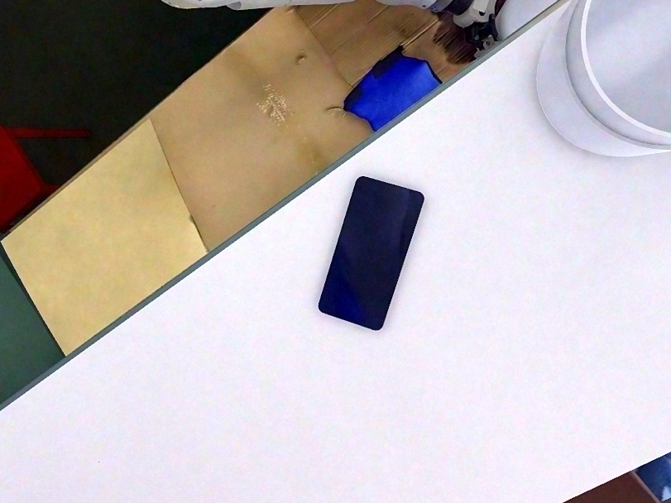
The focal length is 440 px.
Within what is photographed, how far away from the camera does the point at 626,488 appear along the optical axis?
739 millimetres

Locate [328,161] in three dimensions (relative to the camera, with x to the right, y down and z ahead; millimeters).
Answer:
(-17, -184, 903)

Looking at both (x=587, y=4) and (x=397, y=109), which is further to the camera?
(x=397, y=109)

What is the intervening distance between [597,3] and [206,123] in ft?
2.430

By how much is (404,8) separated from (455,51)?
0.429ft

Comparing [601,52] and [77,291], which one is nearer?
[601,52]

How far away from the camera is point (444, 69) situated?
85.9 centimetres

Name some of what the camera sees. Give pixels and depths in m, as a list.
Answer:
- white bowl [553, 100]: 0.403 m
- black phone [371, 211]: 0.463 m

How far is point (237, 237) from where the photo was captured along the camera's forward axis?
500mm

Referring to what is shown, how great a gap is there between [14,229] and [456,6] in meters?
1.081

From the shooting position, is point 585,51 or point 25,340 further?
point 25,340

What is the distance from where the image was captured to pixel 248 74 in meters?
0.922

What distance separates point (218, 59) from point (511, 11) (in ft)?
1.871

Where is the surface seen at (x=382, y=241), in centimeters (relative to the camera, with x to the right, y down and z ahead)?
(4.8, -1.1, 46.4)

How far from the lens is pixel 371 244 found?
1.528 ft

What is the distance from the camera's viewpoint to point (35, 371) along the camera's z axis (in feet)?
3.407

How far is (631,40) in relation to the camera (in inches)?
15.89

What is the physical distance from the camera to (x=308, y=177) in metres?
0.910
